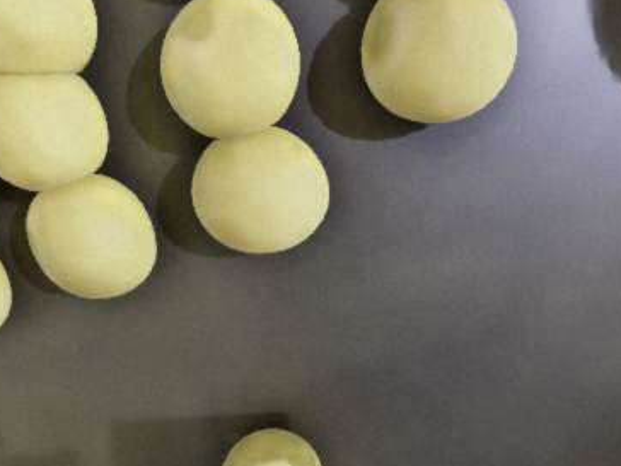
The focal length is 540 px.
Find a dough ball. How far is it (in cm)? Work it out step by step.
Position in the image: (69, 125)
Edges: (34, 73), (34, 190)
Apparent size = 190 - 73 = 117 px
Physical size ≈ 2.6 cm
Distance from the camera = focal length × physical size / apparent size = 540 × 2.6 / 117 = 12.0 cm
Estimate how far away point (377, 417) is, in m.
0.180
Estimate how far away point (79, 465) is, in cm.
19.1
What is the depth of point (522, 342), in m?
0.167
